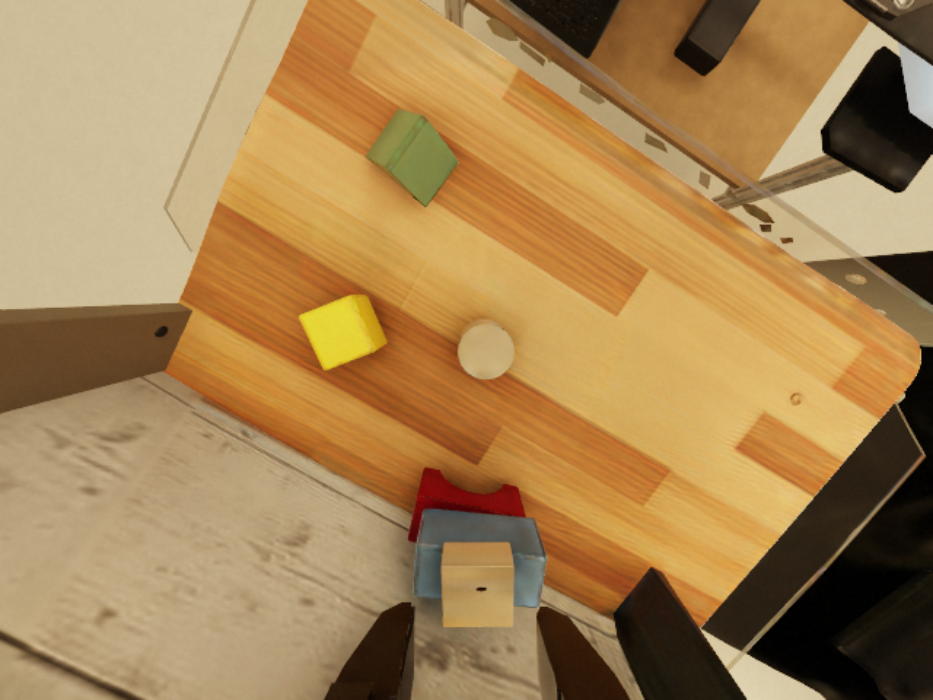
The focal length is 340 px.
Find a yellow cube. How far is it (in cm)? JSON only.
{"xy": [356, 324], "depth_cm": 16.2}
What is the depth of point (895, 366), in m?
0.196
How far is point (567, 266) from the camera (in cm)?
18.7
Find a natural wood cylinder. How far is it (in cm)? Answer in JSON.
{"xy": [481, 358], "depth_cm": 16.5}
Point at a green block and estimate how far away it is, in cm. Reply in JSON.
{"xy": [429, 159], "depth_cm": 16.7}
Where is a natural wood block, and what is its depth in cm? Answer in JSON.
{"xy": [468, 601], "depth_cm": 13.9}
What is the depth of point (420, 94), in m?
0.172
